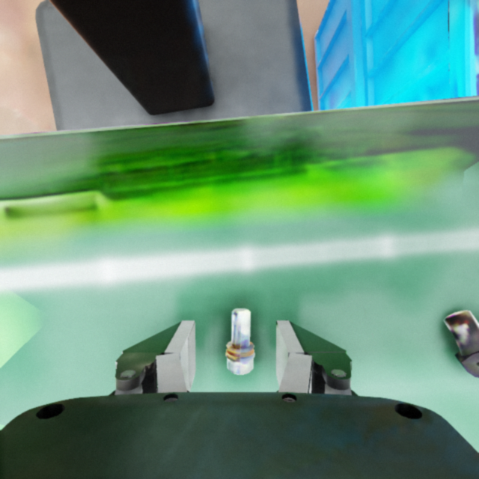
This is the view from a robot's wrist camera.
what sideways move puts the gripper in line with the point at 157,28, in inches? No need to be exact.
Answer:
To line the gripper up with the point at 157,28, it needs to move 4 inches to the left.
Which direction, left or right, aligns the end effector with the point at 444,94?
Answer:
In this image, the point at 444,94 sits on the gripper's right.
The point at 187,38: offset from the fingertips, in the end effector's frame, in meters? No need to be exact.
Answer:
In the end effector's own frame, reaching the point at 187,38 takes a move of 0.07 meters to the left, 0.30 meters up and 0.28 meters forward.
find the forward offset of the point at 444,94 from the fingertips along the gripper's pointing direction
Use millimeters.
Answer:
The approach-axis offset between the TCP and the point at 444,94 is 245 millimeters.
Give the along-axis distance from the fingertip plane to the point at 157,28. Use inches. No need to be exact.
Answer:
Along where the gripper points, the separation between its tips and the point at 157,28 is 10 inches.
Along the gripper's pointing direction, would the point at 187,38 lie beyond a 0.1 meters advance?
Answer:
yes
